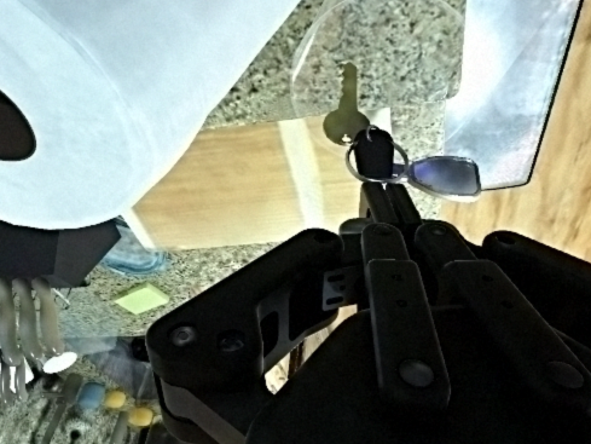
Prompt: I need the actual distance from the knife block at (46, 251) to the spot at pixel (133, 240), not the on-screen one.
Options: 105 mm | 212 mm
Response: 212 mm

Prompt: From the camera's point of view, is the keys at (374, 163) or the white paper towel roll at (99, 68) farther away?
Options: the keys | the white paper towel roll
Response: the keys

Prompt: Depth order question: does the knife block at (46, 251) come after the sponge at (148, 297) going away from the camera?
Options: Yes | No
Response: No

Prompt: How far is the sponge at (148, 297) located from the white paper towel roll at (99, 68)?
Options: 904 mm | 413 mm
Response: 904 mm

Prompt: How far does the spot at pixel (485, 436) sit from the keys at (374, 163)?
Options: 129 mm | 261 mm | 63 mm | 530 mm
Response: 129 mm

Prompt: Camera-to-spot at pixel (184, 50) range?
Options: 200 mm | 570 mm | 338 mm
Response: 200 mm

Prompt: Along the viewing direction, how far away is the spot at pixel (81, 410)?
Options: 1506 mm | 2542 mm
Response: 1506 mm

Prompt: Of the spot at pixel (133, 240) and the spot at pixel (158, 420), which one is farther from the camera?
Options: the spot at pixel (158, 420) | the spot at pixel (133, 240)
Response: the spot at pixel (158, 420)

